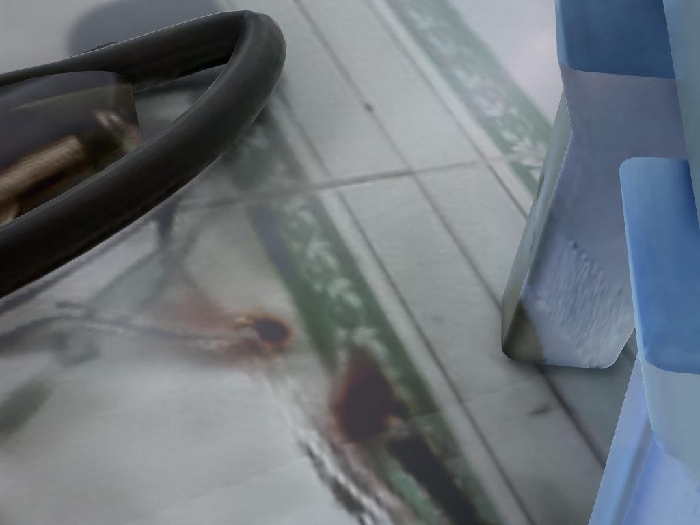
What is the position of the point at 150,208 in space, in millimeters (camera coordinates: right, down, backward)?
(-79, -22, -612)

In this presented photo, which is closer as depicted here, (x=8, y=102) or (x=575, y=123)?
(x=575, y=123)

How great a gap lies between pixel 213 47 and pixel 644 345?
0.34 meters

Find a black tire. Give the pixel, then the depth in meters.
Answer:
[219,112], 0.647 meters

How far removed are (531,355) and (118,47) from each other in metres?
0.25

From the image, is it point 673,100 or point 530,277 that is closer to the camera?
point 673,100

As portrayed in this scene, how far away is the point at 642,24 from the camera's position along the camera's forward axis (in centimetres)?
54.2

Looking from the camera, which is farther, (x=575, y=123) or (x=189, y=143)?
(x=189, y=143)

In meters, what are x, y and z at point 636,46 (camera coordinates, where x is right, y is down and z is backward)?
(0.102, -0.077, -0.544)

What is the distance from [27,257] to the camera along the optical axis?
56.4 centimetres

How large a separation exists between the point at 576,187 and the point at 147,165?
18.2 cm

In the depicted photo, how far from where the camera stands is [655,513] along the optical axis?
0.40 metres

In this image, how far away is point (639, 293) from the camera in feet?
1.41

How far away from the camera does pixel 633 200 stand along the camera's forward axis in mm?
428

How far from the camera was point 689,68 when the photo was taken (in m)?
0.44

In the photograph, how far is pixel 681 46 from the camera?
1.497 feet

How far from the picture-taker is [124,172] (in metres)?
0.60

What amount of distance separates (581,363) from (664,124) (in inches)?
4.92
